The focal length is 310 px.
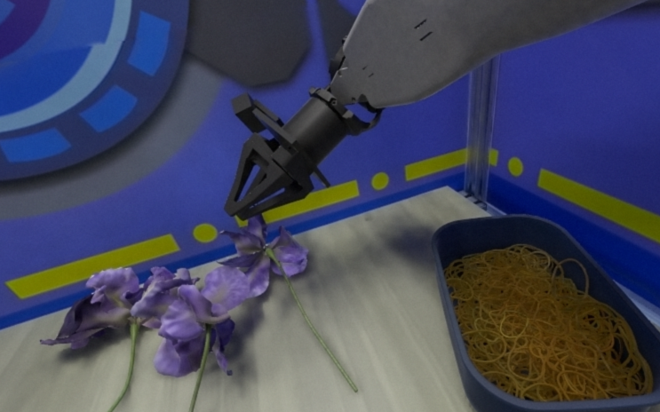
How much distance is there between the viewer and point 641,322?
226mm

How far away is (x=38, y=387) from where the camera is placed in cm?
41.3

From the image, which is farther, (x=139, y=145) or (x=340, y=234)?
(x=340, y=234)

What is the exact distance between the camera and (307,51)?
0.464m

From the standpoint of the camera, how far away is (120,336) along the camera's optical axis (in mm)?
457

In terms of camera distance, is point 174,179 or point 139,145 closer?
point 139,145

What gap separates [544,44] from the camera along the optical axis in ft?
1.350

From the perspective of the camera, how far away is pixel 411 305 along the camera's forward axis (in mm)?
383

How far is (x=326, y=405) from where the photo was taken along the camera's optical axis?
0.994 feet

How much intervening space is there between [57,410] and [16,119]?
0.340 m

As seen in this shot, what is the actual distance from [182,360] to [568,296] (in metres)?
0.448

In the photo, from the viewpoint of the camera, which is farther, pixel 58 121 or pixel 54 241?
pixel 54 241

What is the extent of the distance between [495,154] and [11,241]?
0.770 metres

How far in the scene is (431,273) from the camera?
422 mm

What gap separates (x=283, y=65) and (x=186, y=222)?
0.945ft

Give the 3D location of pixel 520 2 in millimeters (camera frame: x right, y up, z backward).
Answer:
(109, 114, -165)

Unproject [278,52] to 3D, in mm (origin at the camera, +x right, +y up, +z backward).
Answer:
(-64, 212, -456)
